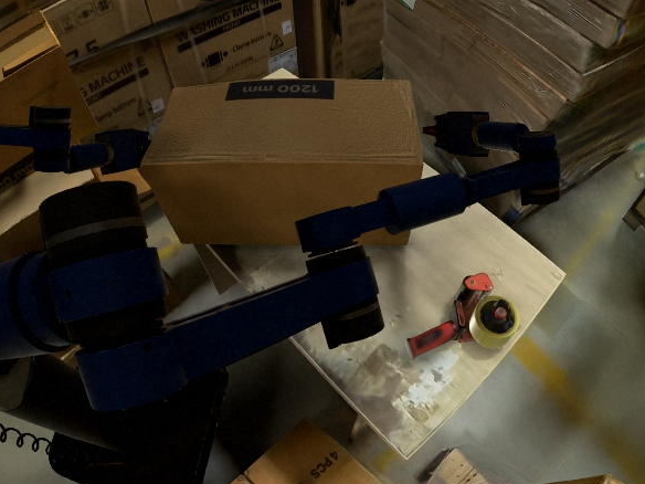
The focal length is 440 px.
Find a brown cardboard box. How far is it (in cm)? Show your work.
Pixel: (287, 174)
Opposite edges: (141, 161), (423, 161)
Size in pixels = 423 − 141 = 282 px
Physical size ≈ 54.2 cm
Distance from the camera = focal length × physical size ÷ size in pixels = 440 × 54.2 ÷ 282 = 84.6 cm
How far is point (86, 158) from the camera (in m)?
0.71
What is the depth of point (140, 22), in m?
1.36
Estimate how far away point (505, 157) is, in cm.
144.0
